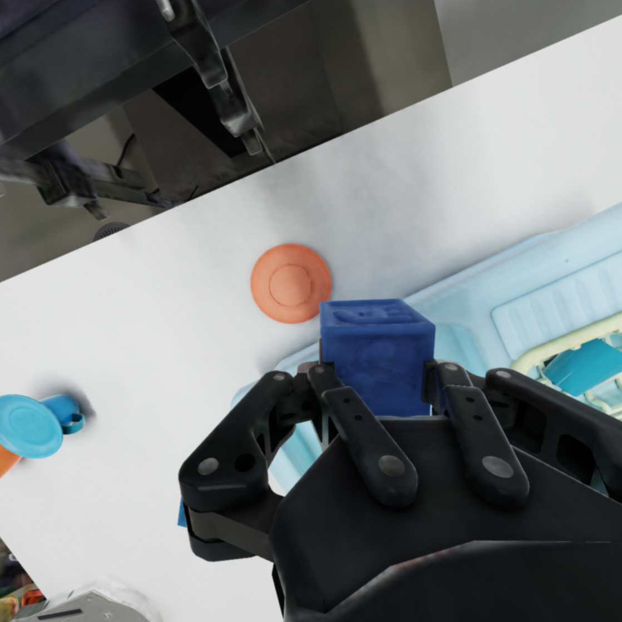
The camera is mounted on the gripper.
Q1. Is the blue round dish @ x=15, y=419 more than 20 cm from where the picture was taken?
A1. Yes.

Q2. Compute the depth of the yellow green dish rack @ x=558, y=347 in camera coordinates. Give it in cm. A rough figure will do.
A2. 22 cm.

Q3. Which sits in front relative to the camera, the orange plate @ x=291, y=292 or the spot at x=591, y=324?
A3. The spot at x=591, y=324.

